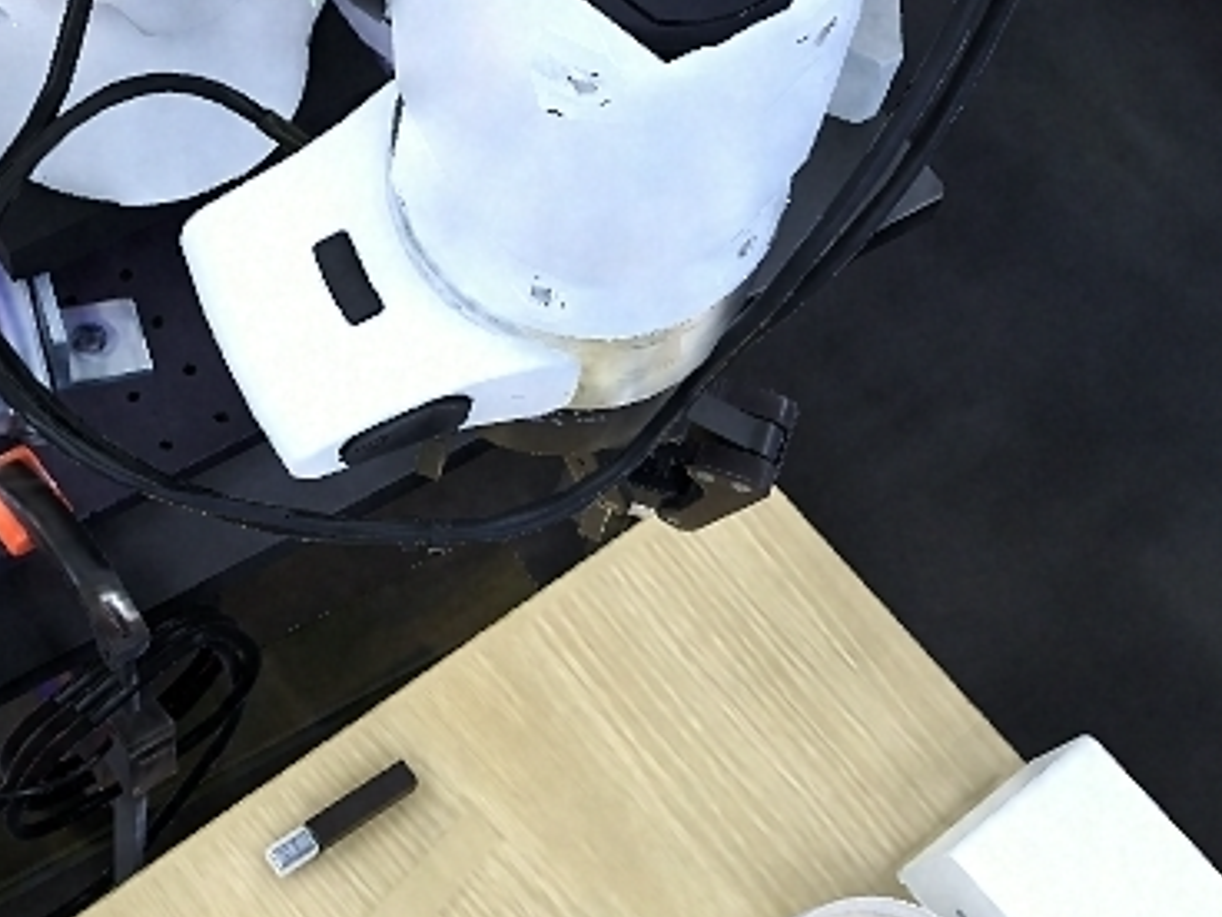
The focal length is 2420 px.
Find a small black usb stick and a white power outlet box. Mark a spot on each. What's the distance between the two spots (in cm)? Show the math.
Small black usb stick: at (287, 858), depth ≈ 87.3 cm
White power outlet box: at (1104, 868), depth ≈ 87.3 cm
Offset in the image plane ≈ 29.5 cm
Depth offset = 87.3 - 87.3 = 0.0 cm
Distance = √(offset in the image plane² + depth offset²) = √(29.5² + 0.0²) = 29.5 cm
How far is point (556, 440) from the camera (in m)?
0.600
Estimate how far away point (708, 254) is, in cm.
50.0
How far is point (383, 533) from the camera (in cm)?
58.0
